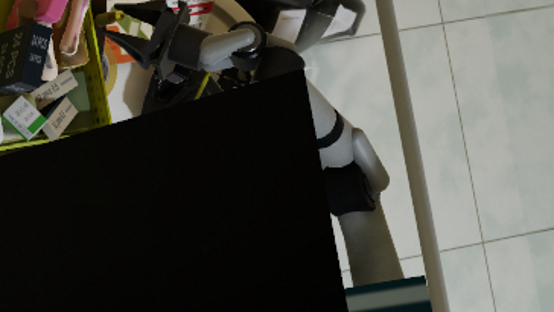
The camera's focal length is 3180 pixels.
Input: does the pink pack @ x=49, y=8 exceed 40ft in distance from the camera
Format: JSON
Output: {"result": false}
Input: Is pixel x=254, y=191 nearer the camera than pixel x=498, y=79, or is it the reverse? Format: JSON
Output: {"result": "pixel x=254, y=191"}
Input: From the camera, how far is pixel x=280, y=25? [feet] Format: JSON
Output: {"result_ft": 17.6}
